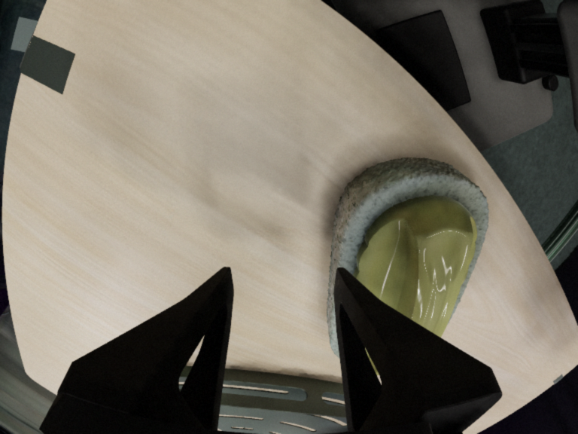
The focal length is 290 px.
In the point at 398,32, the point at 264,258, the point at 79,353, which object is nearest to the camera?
the point at 264,258

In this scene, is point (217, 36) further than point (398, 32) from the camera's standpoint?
No

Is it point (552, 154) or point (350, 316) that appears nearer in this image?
point (350, 316)

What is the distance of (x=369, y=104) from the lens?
118 millimetres

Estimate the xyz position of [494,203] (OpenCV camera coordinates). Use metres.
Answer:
(0.120, -0.008, 0.141)

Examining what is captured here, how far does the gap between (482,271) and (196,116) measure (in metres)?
0.20

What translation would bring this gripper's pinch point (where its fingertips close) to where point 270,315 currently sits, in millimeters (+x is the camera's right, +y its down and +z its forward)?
(-10, 38, 64)

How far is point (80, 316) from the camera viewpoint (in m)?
0.19

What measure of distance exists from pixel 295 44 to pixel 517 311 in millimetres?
265

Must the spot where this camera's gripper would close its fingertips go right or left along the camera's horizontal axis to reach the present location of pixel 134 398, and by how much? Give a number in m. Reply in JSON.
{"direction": "left", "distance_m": 0.025}

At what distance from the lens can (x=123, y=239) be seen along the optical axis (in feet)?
0.50

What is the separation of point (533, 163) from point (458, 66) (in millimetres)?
619

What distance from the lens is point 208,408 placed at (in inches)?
3.20

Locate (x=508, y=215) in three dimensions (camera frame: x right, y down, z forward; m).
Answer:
(0.136, -0.001, 0.145)

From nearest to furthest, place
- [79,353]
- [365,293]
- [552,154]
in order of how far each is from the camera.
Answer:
[365,293] → [79,353] → [552,154]

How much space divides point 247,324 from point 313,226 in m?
0.09

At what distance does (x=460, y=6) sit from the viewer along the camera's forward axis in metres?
0.40

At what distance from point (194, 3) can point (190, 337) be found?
124mm

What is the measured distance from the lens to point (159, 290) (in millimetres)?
172

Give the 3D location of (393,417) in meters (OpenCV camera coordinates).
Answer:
(0.022, 0.042, 0.048)

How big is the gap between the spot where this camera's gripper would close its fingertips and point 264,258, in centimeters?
4.3

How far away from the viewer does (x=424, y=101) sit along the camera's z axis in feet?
0.38

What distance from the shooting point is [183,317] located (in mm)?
69

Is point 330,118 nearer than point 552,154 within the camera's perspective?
Yes

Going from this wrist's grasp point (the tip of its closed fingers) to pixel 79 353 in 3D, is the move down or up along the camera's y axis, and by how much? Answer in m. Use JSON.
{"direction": "down", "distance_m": 0.117}

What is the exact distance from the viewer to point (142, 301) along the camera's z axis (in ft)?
0.59

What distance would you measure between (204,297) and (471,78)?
63.7 centimetres
